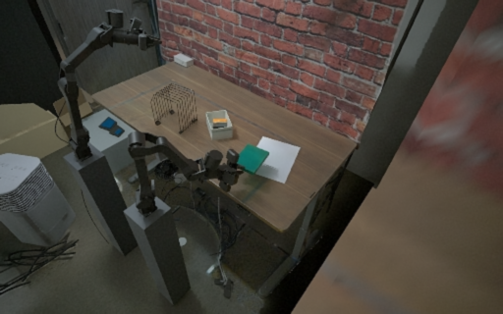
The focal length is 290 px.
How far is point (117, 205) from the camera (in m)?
1.698
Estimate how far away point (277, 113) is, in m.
1.785
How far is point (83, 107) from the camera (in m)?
2.574
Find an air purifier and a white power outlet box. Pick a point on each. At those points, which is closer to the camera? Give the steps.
Air purifier: pixel (29, 218), depth ≈ 178.8 cm
White power outlet box: pixel (186, 62), depth ≈ 211.0 cm
Comparison: 178.8 < 211.0
Closer to the camera: air purifier
